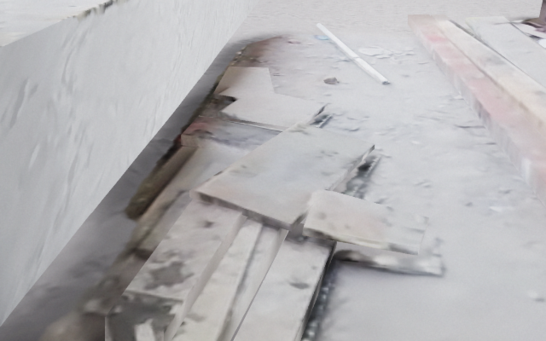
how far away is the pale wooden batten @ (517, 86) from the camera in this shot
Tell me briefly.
Around 56 inches.

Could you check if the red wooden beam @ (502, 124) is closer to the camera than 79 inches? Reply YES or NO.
YES

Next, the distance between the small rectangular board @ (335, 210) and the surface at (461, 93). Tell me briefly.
Just about 34 inches.

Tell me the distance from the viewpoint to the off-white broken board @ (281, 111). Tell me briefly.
It's about 53 inches away.

